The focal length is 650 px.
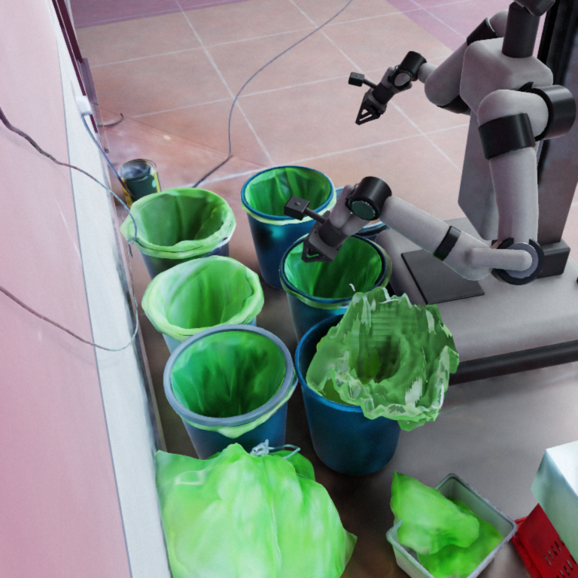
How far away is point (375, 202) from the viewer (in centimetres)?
115.7

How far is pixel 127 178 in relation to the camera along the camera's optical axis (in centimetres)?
220.7

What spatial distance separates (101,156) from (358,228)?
136.5cm

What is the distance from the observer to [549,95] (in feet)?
3.783

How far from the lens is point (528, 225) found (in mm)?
1137

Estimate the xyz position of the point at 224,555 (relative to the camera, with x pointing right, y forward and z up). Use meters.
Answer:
(-0.098, 0.988, -0.406)

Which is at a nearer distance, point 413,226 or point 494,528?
point 413,226

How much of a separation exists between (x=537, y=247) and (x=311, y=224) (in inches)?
28.27

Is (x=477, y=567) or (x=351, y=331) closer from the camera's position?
(x=477, y=567)

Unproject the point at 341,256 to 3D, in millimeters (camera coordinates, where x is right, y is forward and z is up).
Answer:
(134, 1657, 84)

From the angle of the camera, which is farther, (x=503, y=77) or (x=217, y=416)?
(x=217, y=416)

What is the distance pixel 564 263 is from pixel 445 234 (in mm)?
591

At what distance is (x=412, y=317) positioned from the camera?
4.303 ft

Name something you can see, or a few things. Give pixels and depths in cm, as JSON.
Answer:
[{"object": "tied bag", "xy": [208, 513], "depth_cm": 100.9}, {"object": "grey plastic tub", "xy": [478, 503], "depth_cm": 128.1}, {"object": "green bag", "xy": [385, 373], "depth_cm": 138.3}]

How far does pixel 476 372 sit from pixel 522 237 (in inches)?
19.62

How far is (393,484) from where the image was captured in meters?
1.288

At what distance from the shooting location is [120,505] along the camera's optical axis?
27.56 inches

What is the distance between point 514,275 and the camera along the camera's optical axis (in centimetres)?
114.1
